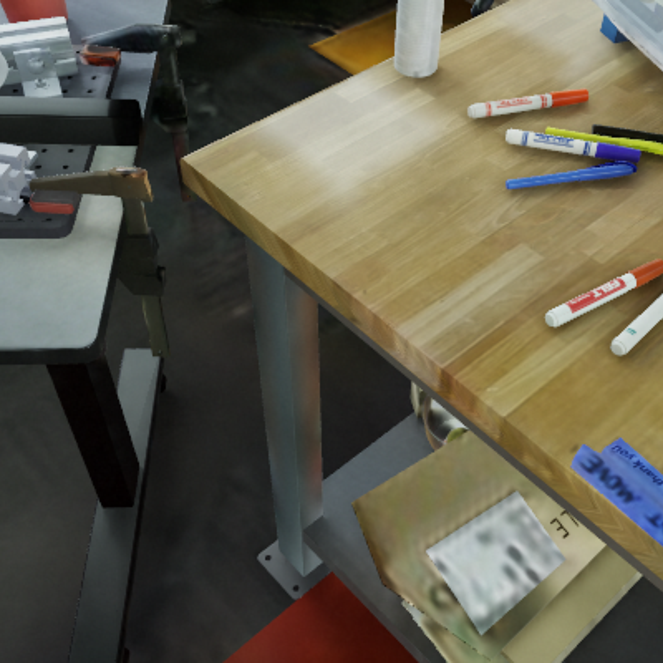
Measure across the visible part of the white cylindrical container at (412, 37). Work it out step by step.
Physical size ≈ 4.9 cm
Opposite edges: (396, 37), (440, 39)
Apparent size = √((440 - 396)² + (39 - 37)²) = 44 px
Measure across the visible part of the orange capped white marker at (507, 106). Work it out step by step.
Physical size ≈ 9.5 cm
Opposite edges: (467, 112), (551, 100)
Apparent size = √((551 - 467)² + (112 - 100)²) = 85 px
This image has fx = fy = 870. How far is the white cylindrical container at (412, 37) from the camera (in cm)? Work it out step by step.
Distance from the camera = focal length × physical size / apparent size = 870 × 4.9 / 44 = 96.9 cm
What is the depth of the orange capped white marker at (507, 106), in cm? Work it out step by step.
Distance from the camera = focal length × physical size / apparent size = 870 × 9.5 / 85 = 97.2 cm
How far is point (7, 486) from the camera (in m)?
1.475
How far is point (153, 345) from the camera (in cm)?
92.2
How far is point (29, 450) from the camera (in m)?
1.525
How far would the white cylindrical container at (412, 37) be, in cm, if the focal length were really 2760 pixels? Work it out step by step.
Distance from the camera = focal length × physical size / apparent size = 2760 × 4.9 / 44 = 307.4 cm
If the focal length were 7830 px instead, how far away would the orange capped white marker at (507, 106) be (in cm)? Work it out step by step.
Distance from the camera = focal length × physical size / apparent size = 7830 × 9.5 / 85 = 875.1 cm
